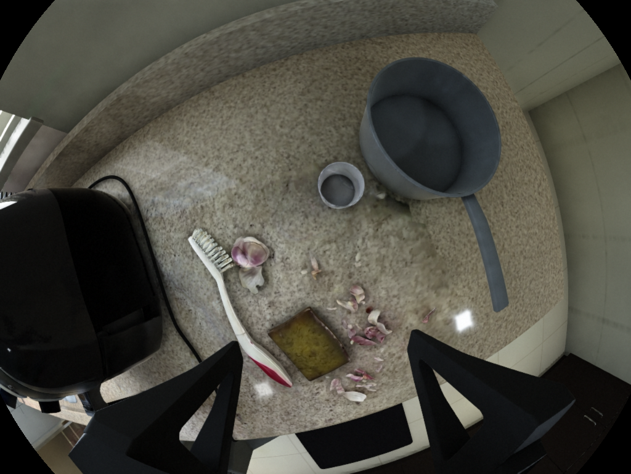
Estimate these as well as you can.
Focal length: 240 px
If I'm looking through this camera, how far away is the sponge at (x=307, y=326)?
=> 0.292 m
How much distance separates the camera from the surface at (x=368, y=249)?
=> 0.306 m
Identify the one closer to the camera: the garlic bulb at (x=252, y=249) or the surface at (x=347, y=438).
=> the garlic bulb at (x=252, y=249)
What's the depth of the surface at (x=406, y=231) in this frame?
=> 0.305 m
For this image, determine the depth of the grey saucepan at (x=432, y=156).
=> 0.297 m
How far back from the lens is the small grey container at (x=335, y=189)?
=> 0.302 m
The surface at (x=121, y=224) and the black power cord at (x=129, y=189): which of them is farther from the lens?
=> the black power cord at (x=129, y=189)
